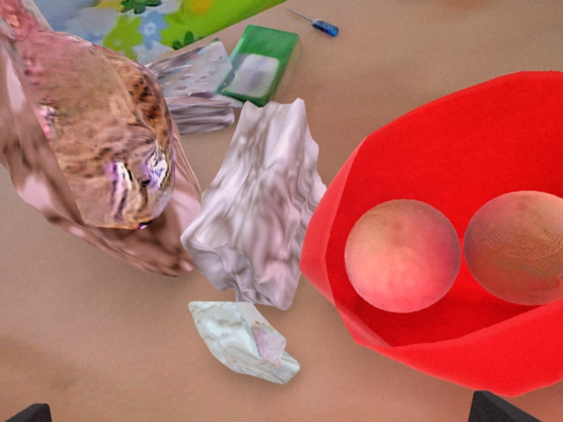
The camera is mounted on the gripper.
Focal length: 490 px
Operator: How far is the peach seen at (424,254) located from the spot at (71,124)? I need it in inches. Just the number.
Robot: 9.0
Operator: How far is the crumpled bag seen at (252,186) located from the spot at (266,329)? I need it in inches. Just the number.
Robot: 3.4
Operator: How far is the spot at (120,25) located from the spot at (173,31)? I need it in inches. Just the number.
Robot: 4.3
